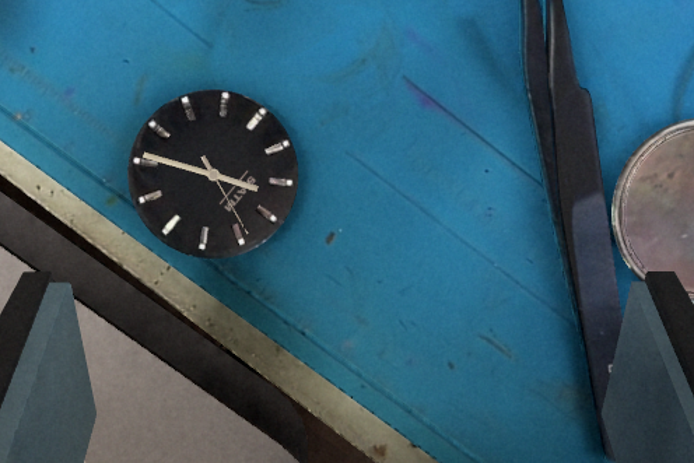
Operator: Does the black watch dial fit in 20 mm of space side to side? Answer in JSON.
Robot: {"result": false}
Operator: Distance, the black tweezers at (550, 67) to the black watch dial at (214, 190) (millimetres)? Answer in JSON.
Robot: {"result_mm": 71}
